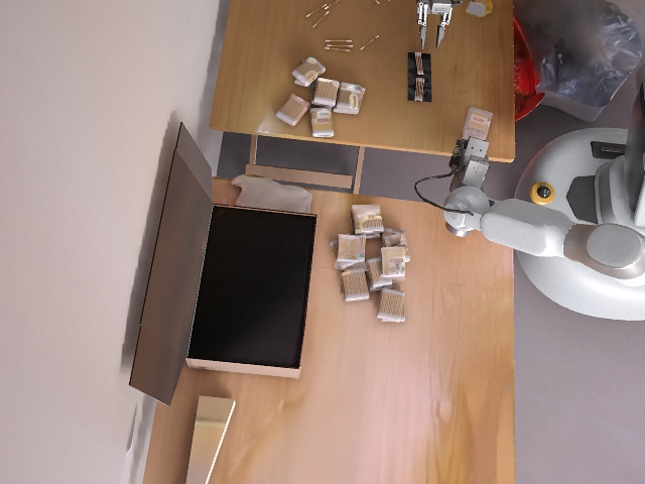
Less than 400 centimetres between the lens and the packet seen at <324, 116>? yes
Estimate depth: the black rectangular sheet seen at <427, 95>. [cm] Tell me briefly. I'd estimate 185 centimetres.
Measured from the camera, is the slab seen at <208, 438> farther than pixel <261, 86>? no
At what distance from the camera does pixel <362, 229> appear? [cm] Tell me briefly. Somewhere near 167 centimetres.
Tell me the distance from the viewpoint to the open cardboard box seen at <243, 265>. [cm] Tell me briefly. It's about 156 centimetres away.
